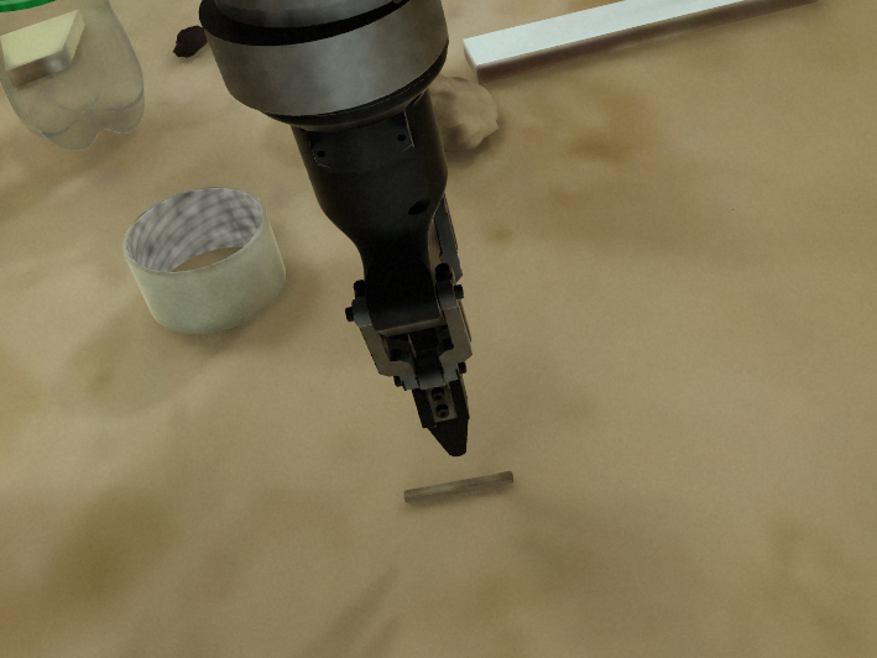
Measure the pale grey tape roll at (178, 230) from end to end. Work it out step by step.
Actual size ≈ 7.9 cm
Edges: (138, 287), (273, 233)
Size in pixels = √((273 - 138)² + (287 - 233)²) = 145 px
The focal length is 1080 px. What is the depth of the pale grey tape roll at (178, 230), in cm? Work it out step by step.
Distance = focal length · actual size / size in pixels = 1080 · 7.9 / 145 = 58.8 cm
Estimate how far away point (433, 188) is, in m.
0.382
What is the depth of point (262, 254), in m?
0.612
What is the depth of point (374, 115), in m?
0.341
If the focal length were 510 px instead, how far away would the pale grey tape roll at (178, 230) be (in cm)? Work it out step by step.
Distance = focal length · actual size / size in pixels = 510 · 7.9 / 145 = 27.8 cm
